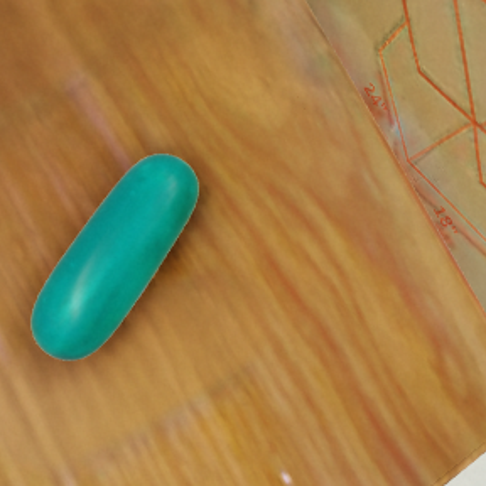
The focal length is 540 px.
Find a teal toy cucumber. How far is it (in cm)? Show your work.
Location: (66, 329)
Edge pixels: (47, 352), (183, 160)
Apparent size = sqrt((183 - 47)^2 + (352 - 160)^2) = 235 px
True size: about 6.9 cm
Depth = focal length * true size / apparent size = 540 * 6.9 / 235 = 15.9 cm
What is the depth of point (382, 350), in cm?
19.5
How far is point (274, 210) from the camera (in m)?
0.194
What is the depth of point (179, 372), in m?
0.176
